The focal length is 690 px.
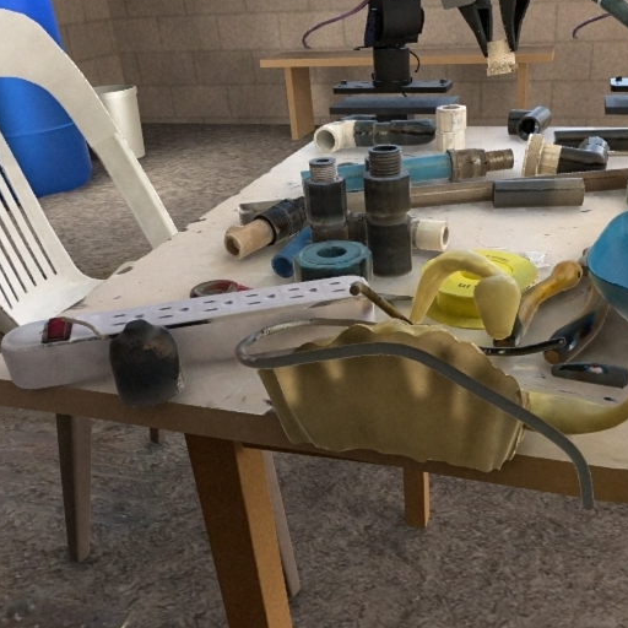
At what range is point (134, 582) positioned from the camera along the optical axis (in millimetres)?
1247

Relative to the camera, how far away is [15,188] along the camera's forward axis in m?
1.226

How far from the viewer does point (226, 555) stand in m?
0.558

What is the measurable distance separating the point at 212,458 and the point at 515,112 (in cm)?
67.3

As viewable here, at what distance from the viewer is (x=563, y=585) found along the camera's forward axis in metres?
1.142

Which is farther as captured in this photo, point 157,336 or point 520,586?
point 520,586

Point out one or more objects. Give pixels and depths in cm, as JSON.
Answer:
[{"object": "dark grey adapter", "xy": [379, 177], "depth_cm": 52.3}]

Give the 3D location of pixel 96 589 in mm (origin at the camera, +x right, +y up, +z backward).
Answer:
(-373, -482, -1238)

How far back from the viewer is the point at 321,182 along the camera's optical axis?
0.543 m

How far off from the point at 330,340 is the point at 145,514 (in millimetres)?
1186

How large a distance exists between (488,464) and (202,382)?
0.191 meters

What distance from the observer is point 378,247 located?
0.543 meters

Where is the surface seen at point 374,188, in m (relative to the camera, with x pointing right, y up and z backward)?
(0.048, 0.094, -0.523)

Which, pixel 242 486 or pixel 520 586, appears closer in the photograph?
pixel 242 486

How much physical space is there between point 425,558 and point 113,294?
0.879m

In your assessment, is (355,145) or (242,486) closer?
(242,486)

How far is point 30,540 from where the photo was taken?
134.0cm

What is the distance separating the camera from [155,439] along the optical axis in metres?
1.567
